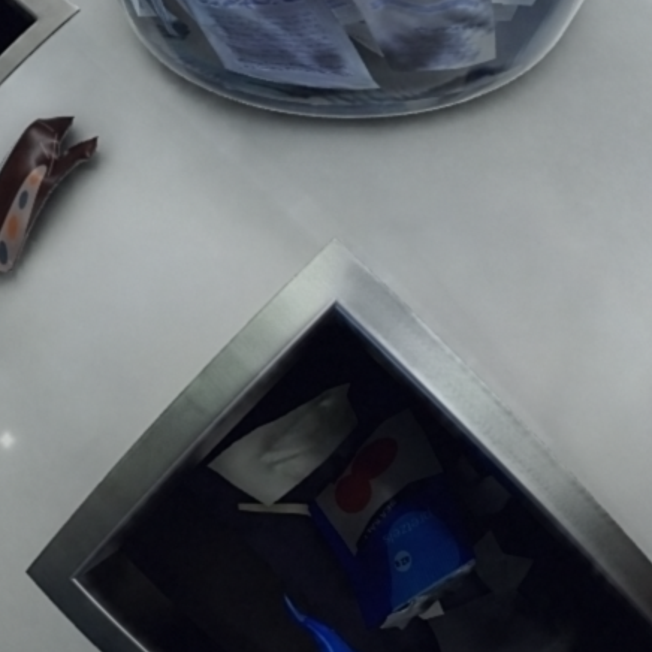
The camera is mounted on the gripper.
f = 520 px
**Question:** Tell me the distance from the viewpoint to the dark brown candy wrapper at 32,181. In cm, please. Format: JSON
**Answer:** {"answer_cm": 18.5}

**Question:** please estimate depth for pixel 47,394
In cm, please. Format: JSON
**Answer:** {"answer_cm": 18.9}

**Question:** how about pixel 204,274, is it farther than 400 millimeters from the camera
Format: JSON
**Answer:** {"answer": false}

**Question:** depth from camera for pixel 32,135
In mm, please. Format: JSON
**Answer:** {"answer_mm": 188}

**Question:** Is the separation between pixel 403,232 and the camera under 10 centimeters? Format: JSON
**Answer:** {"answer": false}

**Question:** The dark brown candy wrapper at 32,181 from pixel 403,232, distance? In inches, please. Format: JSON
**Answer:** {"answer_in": 5.9}

